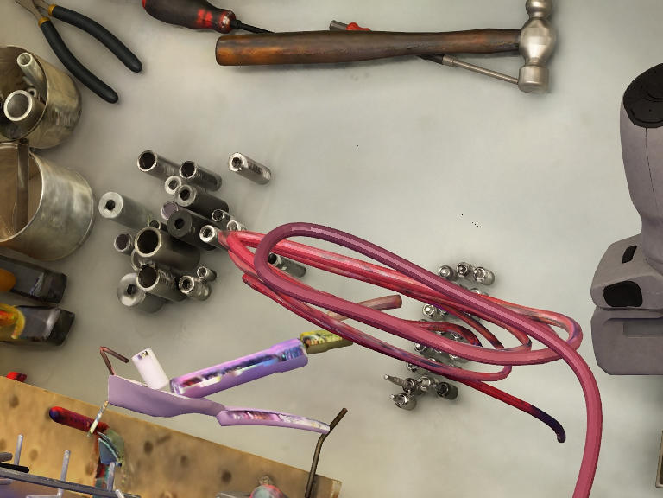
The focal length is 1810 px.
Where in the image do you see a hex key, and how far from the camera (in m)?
(309, 485), 1.566 m

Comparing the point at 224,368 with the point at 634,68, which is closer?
the point at 224,368

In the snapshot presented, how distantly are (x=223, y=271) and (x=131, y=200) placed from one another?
11.6 cm

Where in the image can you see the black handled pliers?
[103, 90]

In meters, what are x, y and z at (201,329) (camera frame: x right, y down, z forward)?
(-0.127, 0.079, 1.772)

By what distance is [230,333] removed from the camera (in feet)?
5.77

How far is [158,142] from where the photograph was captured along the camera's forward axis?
72.44 inches

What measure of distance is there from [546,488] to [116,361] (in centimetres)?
46.9

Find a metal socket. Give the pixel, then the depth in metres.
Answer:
(158, 282), 1.731 metres

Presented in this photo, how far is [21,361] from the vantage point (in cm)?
185.6

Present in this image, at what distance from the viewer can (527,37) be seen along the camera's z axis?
5.445 feet

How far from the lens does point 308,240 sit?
174.2 cm

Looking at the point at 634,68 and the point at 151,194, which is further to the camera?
the point at 151,194

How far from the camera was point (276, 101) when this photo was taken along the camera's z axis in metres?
1.79

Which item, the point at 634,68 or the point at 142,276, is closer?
the point at 634,68

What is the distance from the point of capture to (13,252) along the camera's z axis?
188.8 centimetres

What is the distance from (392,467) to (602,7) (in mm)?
463

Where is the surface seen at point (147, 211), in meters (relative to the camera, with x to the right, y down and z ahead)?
(-0.185, -0.038, 1.812)

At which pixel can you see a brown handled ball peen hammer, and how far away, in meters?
[261, 52], 1.762 meters

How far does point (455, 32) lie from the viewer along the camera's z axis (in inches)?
66.70

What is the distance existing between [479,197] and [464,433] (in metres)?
0.22
